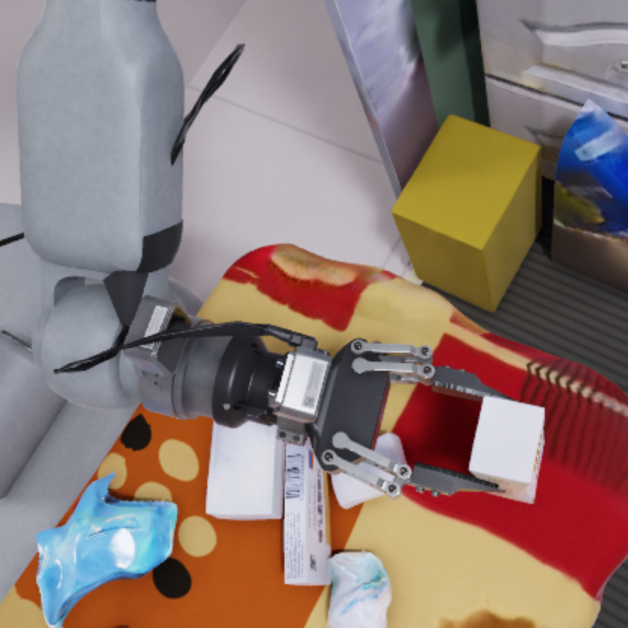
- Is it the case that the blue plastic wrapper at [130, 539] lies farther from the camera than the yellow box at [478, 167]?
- No.
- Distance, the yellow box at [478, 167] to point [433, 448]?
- Approximately 508 mm.
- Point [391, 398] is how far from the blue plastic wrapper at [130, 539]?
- Approximately 250 mm.
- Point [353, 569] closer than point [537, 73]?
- Yes.
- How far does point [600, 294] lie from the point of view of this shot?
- Approximately 1173 mm.
